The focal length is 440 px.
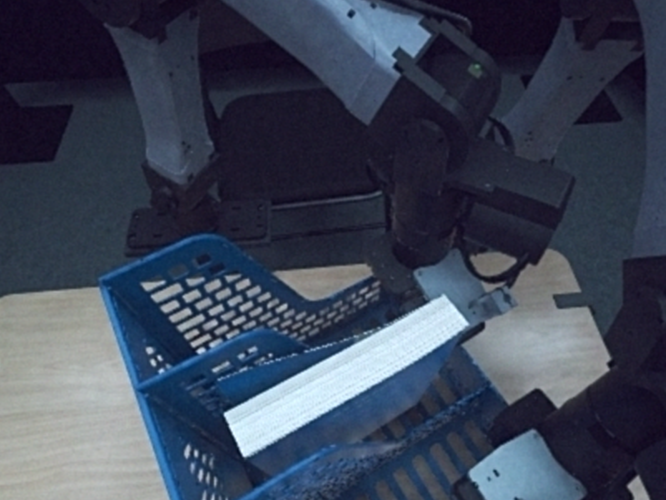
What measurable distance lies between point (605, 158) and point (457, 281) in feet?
4.762

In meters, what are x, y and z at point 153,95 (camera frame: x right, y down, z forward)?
(-0.166, -0.143, 0.418)

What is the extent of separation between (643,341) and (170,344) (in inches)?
13.71

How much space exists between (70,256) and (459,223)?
1.343 metres

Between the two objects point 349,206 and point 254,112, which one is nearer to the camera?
point 254,112

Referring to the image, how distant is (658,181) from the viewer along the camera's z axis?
24.4 centimetres

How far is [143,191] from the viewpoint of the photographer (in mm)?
1498

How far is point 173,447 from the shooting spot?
0.257 meters

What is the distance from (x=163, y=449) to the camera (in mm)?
234

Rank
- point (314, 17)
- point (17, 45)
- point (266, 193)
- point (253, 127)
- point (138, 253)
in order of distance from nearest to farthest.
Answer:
point (314, 17)
point (138, 253)
point (266, 193)
point (253, 127)
point (17, 45)

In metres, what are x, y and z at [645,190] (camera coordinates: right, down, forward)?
(0.188, -0.036, 0.256)

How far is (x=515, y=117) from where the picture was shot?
1.600 ft

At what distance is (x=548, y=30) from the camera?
1.593 meters

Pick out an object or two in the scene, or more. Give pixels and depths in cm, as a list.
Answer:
- book (284, 394): 27.6 cm

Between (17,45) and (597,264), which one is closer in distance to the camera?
(597,264)

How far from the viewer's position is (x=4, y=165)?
1.593m

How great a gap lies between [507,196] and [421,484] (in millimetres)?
323

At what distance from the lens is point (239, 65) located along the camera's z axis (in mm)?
1652
